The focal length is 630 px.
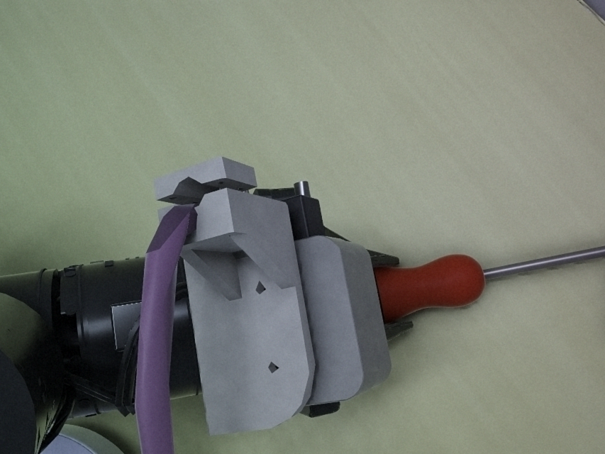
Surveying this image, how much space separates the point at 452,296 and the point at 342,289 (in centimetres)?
15.7

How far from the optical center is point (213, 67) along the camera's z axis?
37.0 cm

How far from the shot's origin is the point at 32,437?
0.146 m

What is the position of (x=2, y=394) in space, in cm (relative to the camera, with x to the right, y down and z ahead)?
(-6.9, 3.9, 14.5)

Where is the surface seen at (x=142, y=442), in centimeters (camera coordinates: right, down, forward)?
(-3.1, 4.2, 12.1)

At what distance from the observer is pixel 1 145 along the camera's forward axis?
38.5 centimetres

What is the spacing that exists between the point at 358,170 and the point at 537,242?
0.329 feet

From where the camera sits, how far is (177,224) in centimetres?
13.4

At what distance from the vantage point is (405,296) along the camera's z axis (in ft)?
0.988

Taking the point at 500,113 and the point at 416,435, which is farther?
the point at 500,113

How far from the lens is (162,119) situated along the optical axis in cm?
37.0

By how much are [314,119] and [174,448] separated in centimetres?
19.5

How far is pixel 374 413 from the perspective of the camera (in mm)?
320

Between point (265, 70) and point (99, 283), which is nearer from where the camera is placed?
point (99, 283)

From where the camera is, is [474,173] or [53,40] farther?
[53,40]

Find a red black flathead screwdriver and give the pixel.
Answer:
(396, 295)

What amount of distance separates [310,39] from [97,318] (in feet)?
0.706

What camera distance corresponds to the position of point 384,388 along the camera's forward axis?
32.1 cm
